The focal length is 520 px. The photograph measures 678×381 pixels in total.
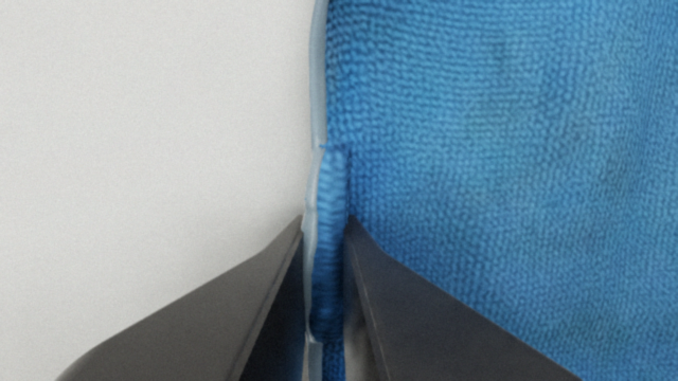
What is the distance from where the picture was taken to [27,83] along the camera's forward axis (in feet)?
0.410

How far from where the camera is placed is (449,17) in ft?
0.384

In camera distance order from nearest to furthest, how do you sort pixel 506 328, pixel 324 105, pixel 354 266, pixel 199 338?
pixel 199 338 → pixel 354 266 → pixel 324 105 → pixel 506 328

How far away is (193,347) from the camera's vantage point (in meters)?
0.061

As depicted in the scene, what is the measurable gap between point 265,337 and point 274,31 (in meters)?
0.081

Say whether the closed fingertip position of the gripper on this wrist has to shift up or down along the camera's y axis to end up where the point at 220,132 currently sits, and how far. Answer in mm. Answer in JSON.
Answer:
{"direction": "up", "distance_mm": 26}

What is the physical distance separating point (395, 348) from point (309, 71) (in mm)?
65

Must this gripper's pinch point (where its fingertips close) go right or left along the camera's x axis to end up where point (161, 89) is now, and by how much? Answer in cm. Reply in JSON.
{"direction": "left", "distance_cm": 4.1}

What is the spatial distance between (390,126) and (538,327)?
6.5cm

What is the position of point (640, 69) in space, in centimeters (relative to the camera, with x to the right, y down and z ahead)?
(7.2, -2.9, 12.4)

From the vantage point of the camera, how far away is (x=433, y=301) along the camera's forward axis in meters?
0.074

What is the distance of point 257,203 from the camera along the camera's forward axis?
0.135m

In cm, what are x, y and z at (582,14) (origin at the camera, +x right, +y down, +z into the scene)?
(5.4, -3.9, 11.6)

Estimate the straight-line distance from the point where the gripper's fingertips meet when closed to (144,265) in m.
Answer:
0.050

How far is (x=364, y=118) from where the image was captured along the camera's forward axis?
11.9cm

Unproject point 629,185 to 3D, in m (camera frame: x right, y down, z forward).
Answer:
(0.074, -0.001, 0.132)

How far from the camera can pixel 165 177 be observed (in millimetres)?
132

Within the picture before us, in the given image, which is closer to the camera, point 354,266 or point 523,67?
point 354,266

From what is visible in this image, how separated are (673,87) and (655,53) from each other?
12 millimetres

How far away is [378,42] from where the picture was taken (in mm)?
114

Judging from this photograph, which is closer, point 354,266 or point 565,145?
point 354,266

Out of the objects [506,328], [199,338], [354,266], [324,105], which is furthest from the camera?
[506,328]

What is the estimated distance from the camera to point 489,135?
0.120 m

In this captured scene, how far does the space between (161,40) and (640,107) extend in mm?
117

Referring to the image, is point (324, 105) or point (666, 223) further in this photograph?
point (666, 223)

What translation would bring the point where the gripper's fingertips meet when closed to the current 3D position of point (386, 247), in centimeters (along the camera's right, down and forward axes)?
(1.4, 0.2, 0.4)

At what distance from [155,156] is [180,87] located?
0.018 metres
